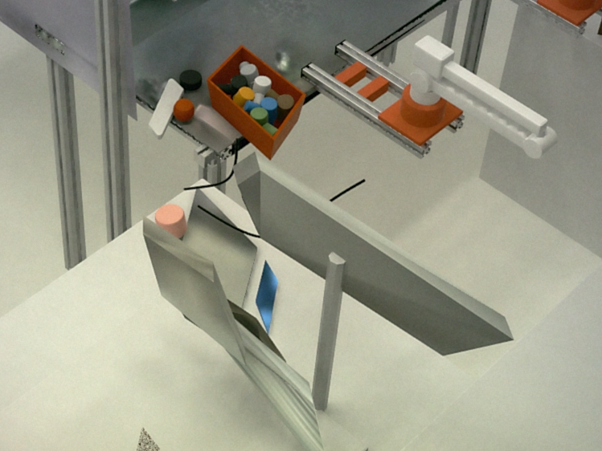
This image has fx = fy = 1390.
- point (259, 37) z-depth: 2.90m
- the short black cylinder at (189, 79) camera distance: 2.77m
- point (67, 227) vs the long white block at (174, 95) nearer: The long white block at (174, 95)
